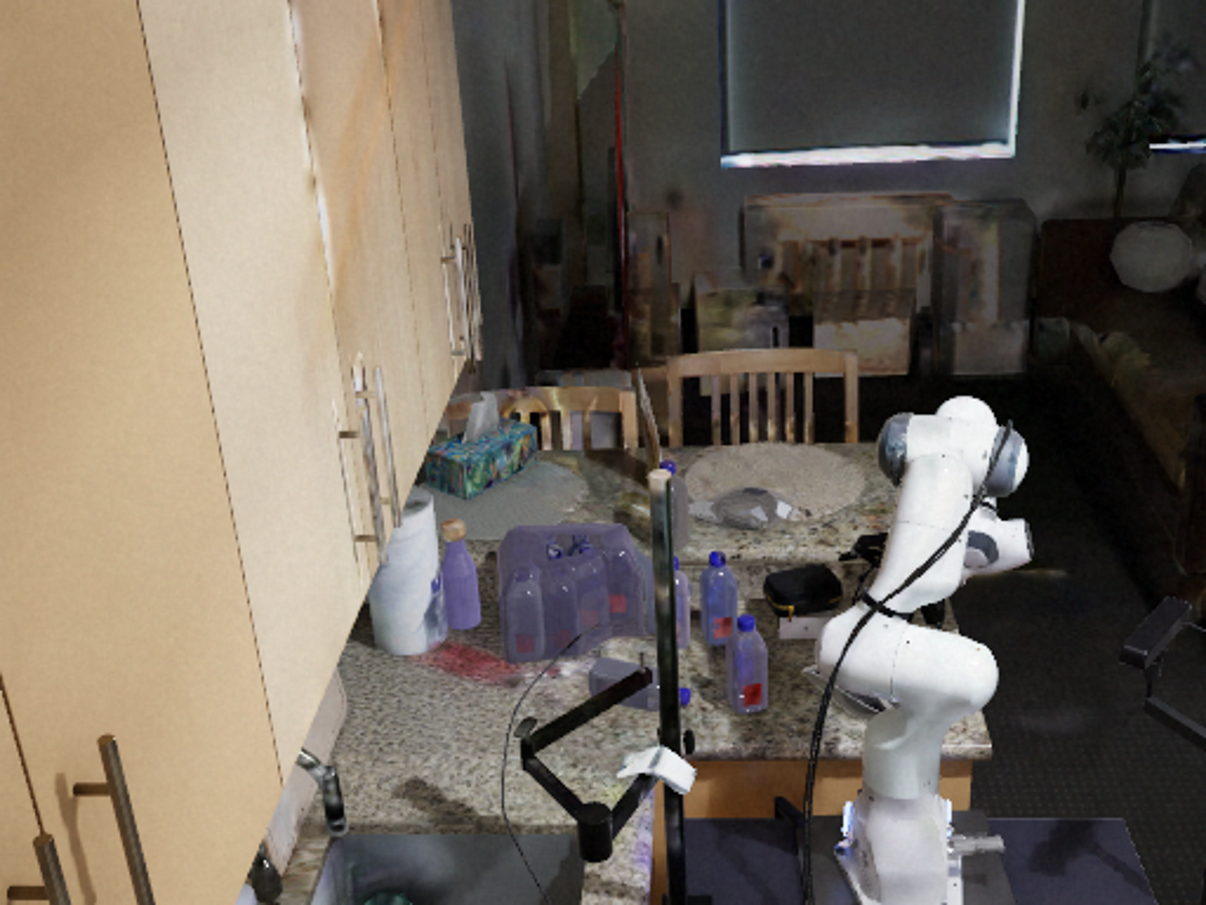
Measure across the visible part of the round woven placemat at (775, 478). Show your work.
Real span ≈ 37.4 cm
Edge pixels: (692, 464), (859, 492)
Span in the image = sqrt((859 - 692)^2 + (492 - 464)^2) = 169 px
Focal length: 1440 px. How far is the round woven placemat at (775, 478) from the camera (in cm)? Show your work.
Distance = focal length * real span / span in the image = 1440 * 37.4 / 169 = 318.7 cm
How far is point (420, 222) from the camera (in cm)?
213.3
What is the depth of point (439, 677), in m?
2.654
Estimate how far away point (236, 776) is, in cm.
129.2
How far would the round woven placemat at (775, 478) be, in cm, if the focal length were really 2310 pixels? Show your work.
Distance = focal length * real span / span in the image = 2310 * 37.4 / 169 = 511.2 cm
